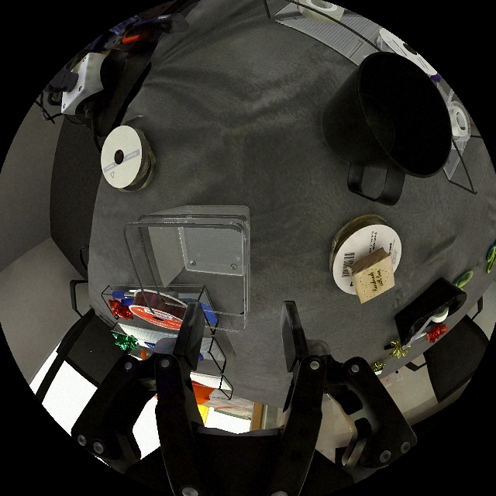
Q: With respect to the TCP, which is closer, the small tan wooden block at column 372, row 268 or the clear bin at column 211, row 270?
(A) the small tan wooden block
(B) the clear bin
A: B
Q: Along the line the hand is pointing, how far ahead of the fingertips does the ribbon roll at column 131, row 153 lie?
(A) 4.6 inches
(B) 3.2 inches
(C) 9.2 inches
(D) 6.5 inches
A: A
Q: Depth reading at the black tape dispenser at column 405, row 322?
(A) 8.1 inches
(B) 13.1 inches
A: A
Q: In which direction and by how much should the end effector translate sideways to align with the black tape dispenser at column 405, row 322?
(A) right by 11.1 inches
(B) left by 11.1 inches
A: A
Q: Should the TCP slide left or right to align with the black mug at column 380, row 130?
(A) right
(B) left
A: A
Q: To center the gripper on the ribbon roll at column 131, row 153, go left or right?
(A) right
(B) left
A: B
Q: To aim at the point at column 142, row 115, where should the TCP go, across and up or down?
(A) left by 5.1 inches, up by 6.3 inches
(B) right by 5.1 inches, down by 6.3 inches
(C) right by 5.1 inches, up by 6.3 inches
(D) left by 5.1 inches, down by 6.3 inches
A: A
